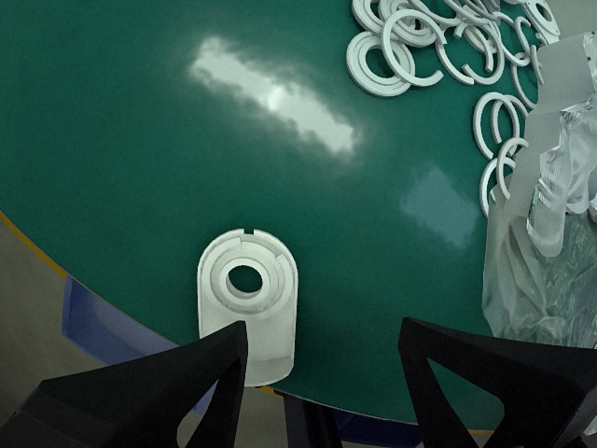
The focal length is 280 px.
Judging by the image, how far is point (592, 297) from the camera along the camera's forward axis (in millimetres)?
204

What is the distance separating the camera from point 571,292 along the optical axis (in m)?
0.188

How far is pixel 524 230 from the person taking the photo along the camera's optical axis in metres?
0.161

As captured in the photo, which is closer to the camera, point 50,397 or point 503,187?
point 50,397

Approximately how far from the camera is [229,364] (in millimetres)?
70

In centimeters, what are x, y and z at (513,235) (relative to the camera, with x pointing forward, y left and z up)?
(15.8, -15.7, -0.8)

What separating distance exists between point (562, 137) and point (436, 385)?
17.5cm

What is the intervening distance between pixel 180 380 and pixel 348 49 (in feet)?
0.516

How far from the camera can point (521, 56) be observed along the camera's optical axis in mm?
136

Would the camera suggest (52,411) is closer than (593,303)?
Yes

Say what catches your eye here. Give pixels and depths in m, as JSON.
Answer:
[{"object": "small white washer", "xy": [376, 82], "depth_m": 0.132}, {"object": "white plastic component", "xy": [267, 257], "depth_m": 0.140}, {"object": "white open ring", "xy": [396, 68], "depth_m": 0.126}]

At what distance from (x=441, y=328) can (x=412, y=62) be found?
0.140 m

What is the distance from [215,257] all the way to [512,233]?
7.83 inches

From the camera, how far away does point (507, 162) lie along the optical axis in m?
0.150

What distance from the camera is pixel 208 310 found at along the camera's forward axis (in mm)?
144

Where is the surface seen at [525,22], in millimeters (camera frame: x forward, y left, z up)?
(129, -190, 169)

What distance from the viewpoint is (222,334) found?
0.238 ft
